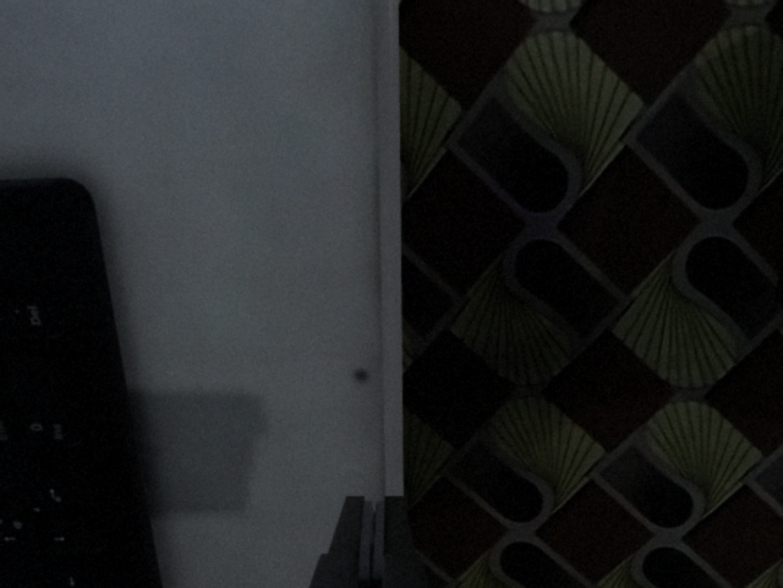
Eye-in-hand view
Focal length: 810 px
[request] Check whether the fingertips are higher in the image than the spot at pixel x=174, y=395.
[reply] No
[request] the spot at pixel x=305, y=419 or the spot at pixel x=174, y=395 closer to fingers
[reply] The spot at pixel x=305, y=419
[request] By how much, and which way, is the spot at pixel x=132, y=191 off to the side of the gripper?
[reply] 0.074m to the left
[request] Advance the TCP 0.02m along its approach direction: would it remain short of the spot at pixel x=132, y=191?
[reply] Yes
